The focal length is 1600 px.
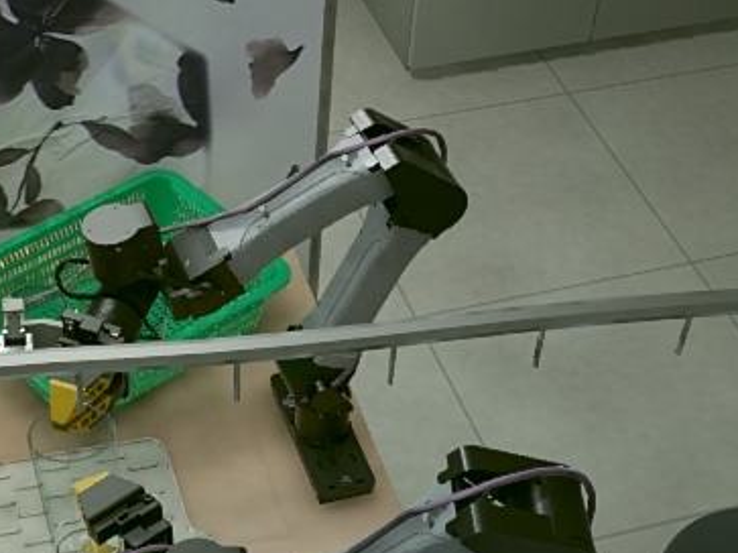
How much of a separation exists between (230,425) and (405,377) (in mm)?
1142

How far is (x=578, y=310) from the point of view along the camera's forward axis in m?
0.969

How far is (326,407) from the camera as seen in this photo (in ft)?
5.818

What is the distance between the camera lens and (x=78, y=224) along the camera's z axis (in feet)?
6.608

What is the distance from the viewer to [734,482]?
2.877m

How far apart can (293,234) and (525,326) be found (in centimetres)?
67.6

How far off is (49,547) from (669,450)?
1.486 m

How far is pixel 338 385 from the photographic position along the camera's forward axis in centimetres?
177.8

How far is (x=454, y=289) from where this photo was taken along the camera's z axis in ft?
10.510

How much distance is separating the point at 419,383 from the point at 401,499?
287mm

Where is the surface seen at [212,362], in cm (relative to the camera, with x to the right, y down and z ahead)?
(-9.1, 5.0, 92.5)

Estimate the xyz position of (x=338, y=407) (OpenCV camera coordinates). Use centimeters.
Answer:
(-3.4, 14.7, 179.1)

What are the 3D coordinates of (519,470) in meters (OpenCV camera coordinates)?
(0.122, 0.158, 1.303)

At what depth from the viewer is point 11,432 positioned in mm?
1863

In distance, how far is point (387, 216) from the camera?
1.665 m

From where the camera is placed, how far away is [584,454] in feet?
9.518

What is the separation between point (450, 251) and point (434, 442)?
528mm

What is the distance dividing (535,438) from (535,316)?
1988 millimetres
